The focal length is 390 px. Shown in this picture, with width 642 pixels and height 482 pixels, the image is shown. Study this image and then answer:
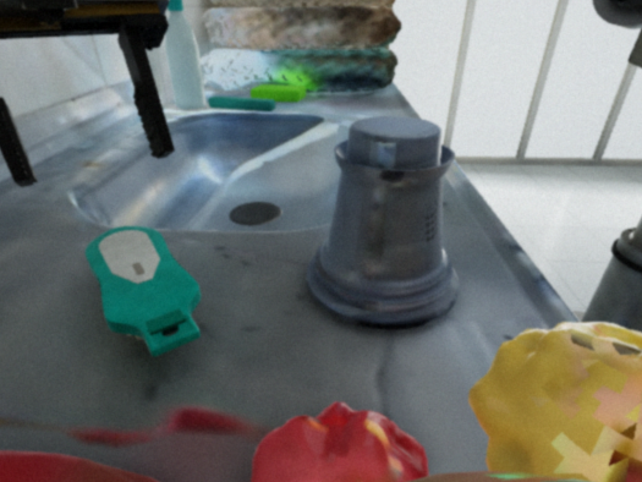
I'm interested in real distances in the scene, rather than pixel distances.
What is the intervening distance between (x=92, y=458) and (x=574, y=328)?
186mm

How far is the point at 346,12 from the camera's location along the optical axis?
0.897 meters

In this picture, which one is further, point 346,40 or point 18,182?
point 346,40

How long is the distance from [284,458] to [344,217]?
0.134 metres

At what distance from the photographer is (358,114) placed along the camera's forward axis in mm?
732

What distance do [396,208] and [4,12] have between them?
0.819 feet

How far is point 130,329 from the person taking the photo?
0.193 metres

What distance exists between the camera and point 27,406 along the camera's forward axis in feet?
0.599

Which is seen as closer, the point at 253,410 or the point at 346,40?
the point at 253,410

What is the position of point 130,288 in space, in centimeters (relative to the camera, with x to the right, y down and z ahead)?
(-10.8, 2.7, 21.6)

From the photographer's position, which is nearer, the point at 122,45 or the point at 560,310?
the point at 560,310

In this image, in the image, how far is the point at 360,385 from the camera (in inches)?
7.65

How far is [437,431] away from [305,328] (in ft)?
0.294

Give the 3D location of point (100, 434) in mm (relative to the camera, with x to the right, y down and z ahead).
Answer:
(-98, 87, 170)

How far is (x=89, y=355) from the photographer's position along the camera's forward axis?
0.211 m

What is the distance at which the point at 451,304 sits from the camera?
0.240 meters

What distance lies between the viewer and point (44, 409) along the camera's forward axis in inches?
7.14
